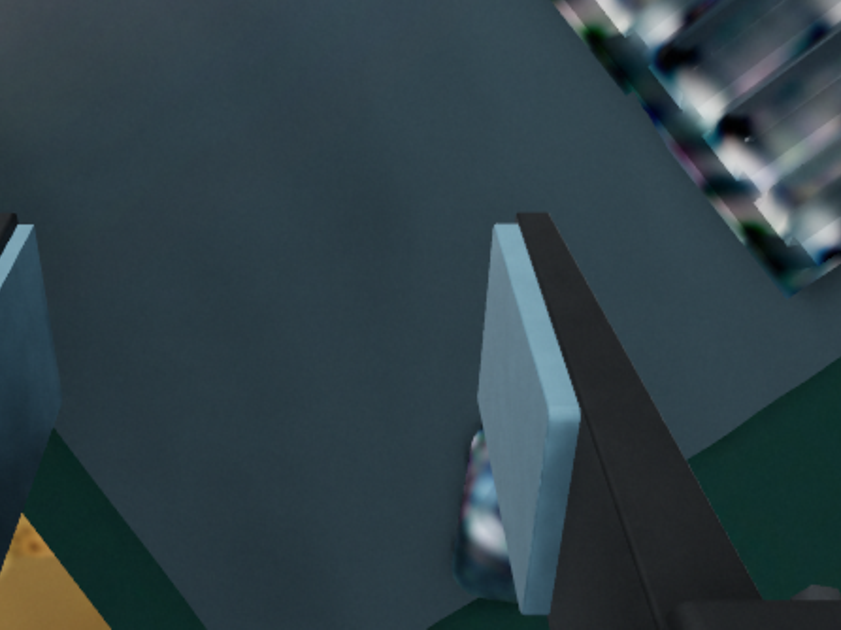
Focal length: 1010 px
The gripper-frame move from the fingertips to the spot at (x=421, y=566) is 2.9 centimeters right, 10.5 centimeters down and 5.3 centimeters forward.
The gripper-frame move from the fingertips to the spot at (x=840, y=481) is 11.8 centimeters right, 7.7 centimeters down and 5.1 centimeters forward.
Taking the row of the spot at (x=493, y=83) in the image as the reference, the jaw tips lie below it.
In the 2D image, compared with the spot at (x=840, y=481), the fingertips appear higher.
